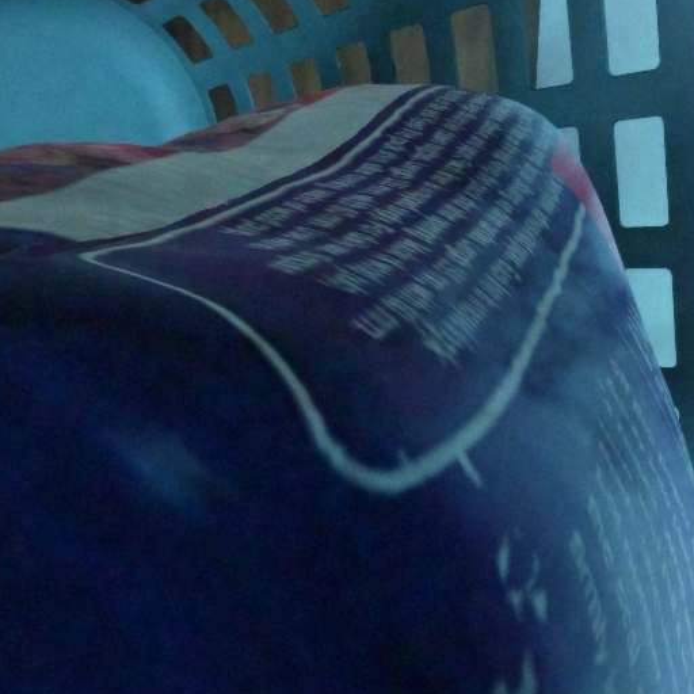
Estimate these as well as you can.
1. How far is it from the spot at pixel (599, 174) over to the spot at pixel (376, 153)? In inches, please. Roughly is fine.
6 in
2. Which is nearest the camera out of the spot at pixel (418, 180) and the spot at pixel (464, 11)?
The spot at pixel (418, 180)
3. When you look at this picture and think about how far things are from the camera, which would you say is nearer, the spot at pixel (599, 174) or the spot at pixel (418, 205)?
The spot at pixel (418, 205)
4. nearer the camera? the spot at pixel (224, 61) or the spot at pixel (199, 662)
The spot at pixel (199, 662)
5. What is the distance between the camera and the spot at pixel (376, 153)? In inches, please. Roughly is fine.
3 in
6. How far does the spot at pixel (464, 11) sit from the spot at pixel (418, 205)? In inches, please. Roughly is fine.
17 in
